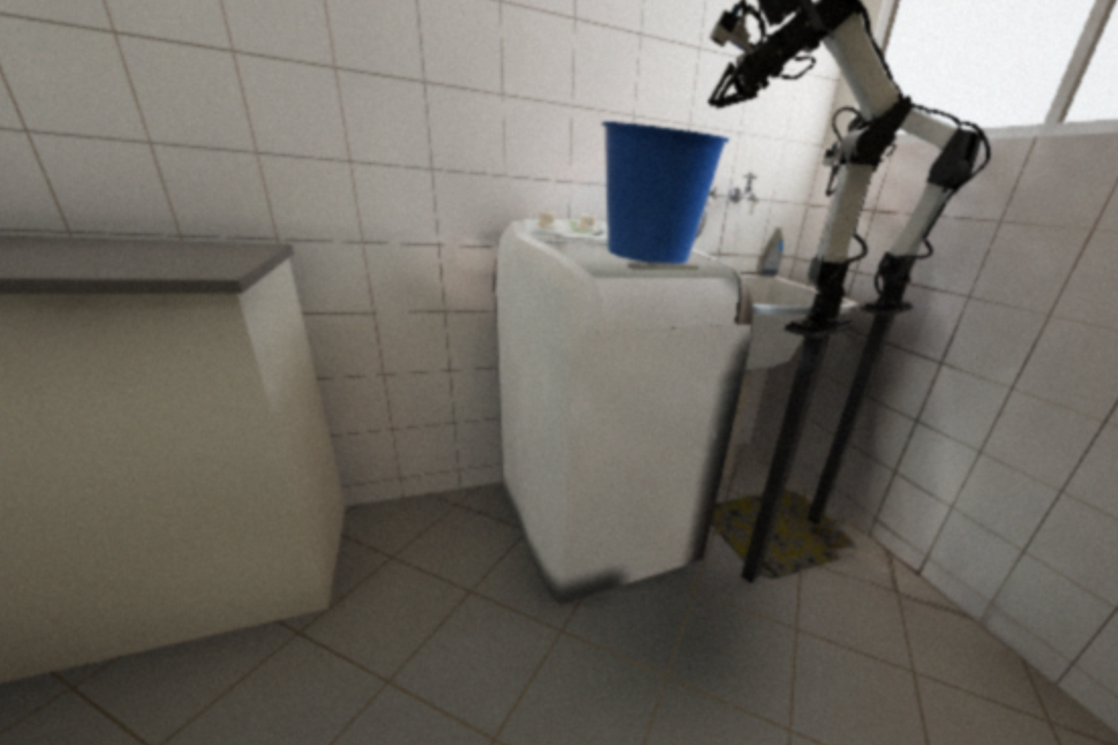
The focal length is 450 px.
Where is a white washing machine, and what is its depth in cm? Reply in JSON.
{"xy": [654, 358], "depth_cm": 106.5}
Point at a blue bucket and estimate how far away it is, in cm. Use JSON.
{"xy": [646, 179], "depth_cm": 97.6}
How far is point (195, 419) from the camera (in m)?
0.937
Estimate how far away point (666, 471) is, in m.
1.250
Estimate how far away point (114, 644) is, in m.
1.075
